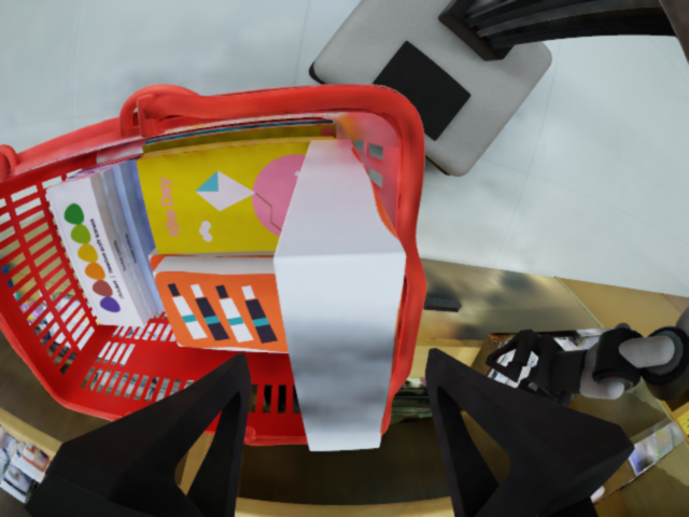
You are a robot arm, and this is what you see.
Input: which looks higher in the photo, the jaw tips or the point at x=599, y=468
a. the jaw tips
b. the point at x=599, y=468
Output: a. the jaw tips
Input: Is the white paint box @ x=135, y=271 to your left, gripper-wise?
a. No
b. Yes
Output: b. Yes
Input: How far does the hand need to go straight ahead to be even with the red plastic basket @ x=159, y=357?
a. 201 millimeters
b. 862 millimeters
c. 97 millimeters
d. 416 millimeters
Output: a. 201 millimeters
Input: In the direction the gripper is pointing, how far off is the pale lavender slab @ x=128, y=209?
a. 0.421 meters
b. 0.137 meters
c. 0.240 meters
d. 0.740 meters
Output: c. 0.240 meters
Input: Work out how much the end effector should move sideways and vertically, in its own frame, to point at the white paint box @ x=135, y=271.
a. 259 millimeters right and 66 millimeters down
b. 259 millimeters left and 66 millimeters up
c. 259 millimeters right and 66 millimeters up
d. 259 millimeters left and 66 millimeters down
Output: d. 259 millimeters left and 66 millimeters down
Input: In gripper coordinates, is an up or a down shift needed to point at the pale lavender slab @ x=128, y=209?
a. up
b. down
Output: a. up
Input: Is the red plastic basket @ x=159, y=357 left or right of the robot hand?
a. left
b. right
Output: a. left
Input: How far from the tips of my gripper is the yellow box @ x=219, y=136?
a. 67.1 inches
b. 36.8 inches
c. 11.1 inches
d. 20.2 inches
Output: c. 11.1 inches
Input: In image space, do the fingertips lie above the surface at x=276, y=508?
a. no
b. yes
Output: b. yes
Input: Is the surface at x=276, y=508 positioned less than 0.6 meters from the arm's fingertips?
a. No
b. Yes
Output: b. Yes
